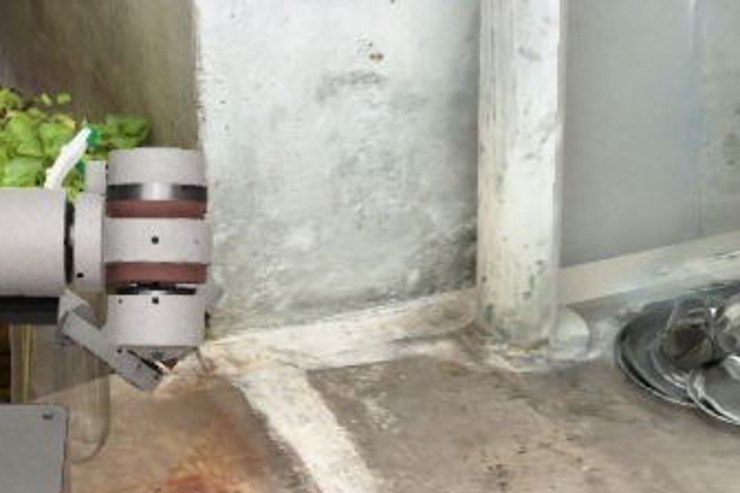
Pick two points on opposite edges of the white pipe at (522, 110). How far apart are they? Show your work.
Actual size ≈ 10.7 cm
Endpoints: (478, 110), (565, 111)
Size in pixels = √((565 - 478)² + (111 - 110)²) = 87 px
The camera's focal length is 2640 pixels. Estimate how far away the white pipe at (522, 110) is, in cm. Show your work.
Depth = focal length × actual size / size in pixels = 2640 × 10.7 / 87 = 324.7 cm
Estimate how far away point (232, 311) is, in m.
3.375
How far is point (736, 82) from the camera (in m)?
3.477
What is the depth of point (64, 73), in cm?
369.8
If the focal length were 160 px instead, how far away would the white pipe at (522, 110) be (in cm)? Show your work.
Depth = focal length × actual size / size in pixels = 160 × 10.7 / 87 = 19.7 cm
